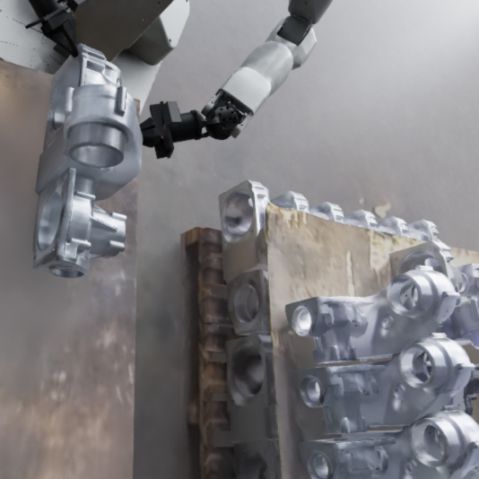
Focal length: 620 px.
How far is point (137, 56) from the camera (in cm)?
190.7
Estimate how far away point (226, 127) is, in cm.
127.0
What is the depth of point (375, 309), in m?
1.560
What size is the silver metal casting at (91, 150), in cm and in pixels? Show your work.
Physical size ≈ 46.5 cm
Edge pixels: (72, 278), (106, 58)
Apparent size = sqrt((106 - 72)^2 + (278 - 58)^2) = 223 px
